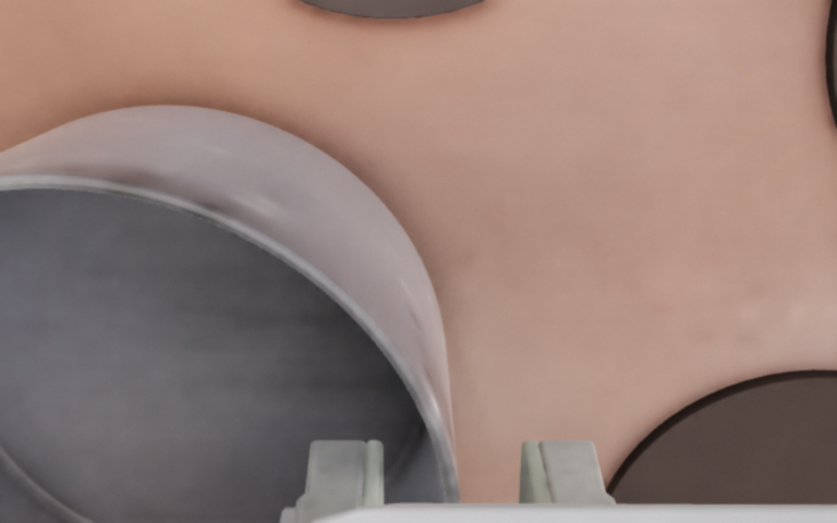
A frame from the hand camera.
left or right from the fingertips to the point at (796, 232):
right
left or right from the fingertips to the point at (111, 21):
left
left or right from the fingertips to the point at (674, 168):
right
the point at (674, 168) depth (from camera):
20.2 centimetres
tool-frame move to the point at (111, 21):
left 6.8 centimetres; up 7.0 centimetres; forward 5.9 centimetres
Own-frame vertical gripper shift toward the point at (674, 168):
up
